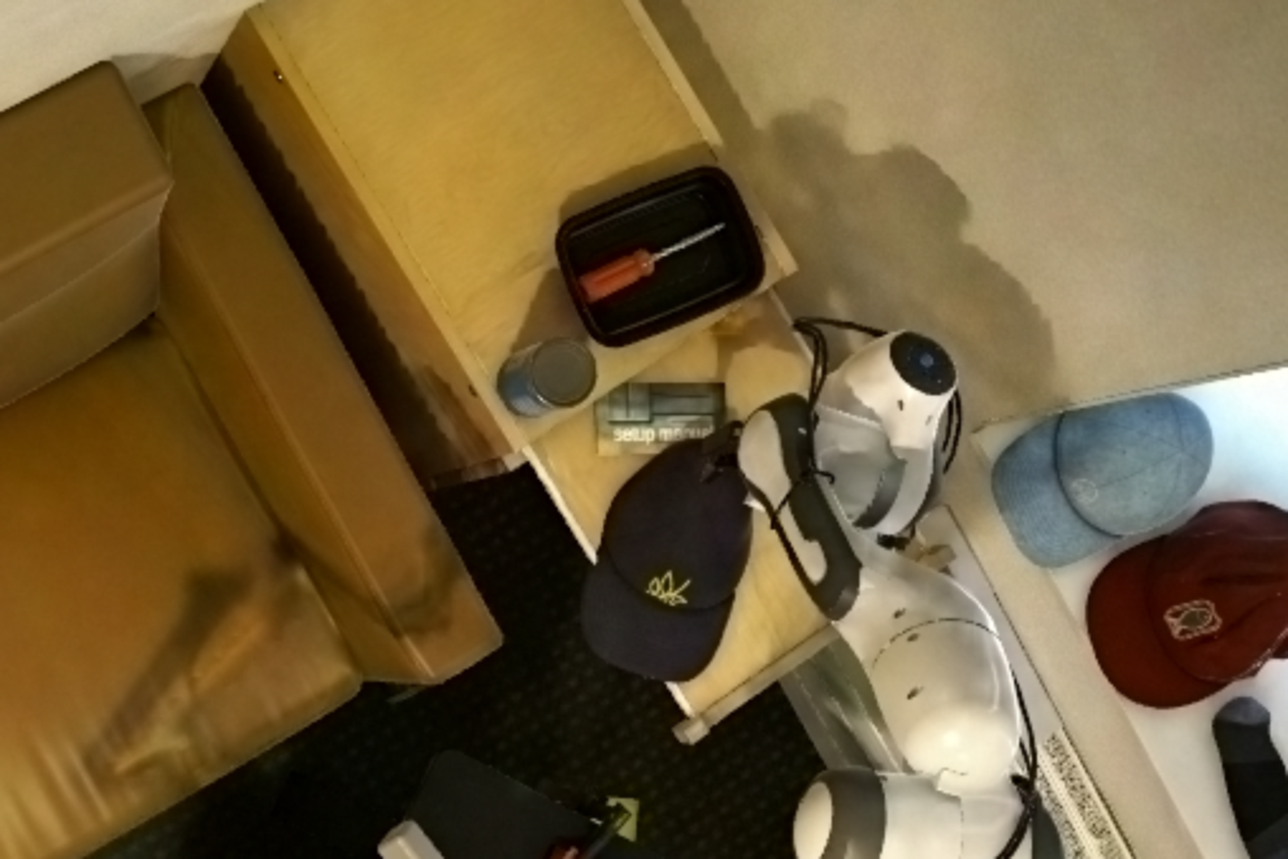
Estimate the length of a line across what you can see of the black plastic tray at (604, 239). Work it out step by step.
True span: about 15.4 cm
Opposite edges: (633, 190), (686, 323)
Span in pixels = sqrt((686 - 633)^2 + (323 - 190)^2) = 143 px
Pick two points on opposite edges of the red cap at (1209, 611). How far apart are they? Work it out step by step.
True span: about 18.9 cm
Opposite edges: (1168, 535), (1246, 679)
Span in pixels = sqrt((1246 - 1168)^2 + (679 - 535)^2) = 164 px
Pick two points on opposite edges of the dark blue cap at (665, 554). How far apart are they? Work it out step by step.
True span: about 16.3 cm
Opposite edges: (600, 534), (739, 578)
Span in pixels = sqrt((739 - 600)^2 + (578 - 534)^2) = 146 px
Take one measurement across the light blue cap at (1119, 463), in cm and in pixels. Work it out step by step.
True span: about 24.4 cm
Opposite edges: (1001, 517), (1211, 423)
Span in pixels = sqrt((1211 - 1001)^2 + (517 - 423)^2) = 230 px
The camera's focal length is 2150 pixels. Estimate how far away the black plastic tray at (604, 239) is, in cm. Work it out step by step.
Depth = focal length * true span / span in pixels = 2150 * 15.4 / 143 = 231.5 cm
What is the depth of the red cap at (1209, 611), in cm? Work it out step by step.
Depth = focal length * true span / span in pixels = 2150 * 18.9 / 164 = 247.8 cm
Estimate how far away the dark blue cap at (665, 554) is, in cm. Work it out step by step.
Depth = focal length * true span / span in pixels = 2150 * 16.3 / 146 = 240.0 cm
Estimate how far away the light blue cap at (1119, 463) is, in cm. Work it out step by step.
Depth = focal length * true span / span in pixels = 2150 * 24.4 / 230 = 228.1 cm
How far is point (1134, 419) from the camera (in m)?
2.335
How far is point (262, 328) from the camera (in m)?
2.292
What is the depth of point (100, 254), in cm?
219.4
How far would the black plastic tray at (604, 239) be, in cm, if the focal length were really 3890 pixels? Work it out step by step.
Depth = focal length * true span / span in pixels = 3890 * 15.4 / 143 = 418.9 cm
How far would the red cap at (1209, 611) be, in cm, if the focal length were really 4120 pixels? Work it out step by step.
Depth = focal length * true span / span in pixels = 4120 * 18.9 / 164 = 474.8 cm
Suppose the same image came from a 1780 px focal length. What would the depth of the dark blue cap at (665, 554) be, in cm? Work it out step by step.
Depth = focal length * true span / span in pixels = 1780 * 16.3 / 146 = 198.7 cm
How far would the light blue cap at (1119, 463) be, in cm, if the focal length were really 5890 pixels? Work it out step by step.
Depth = focal length * true span / span in pixels = 5890 * 24.4 / 230 = 624.9 cm
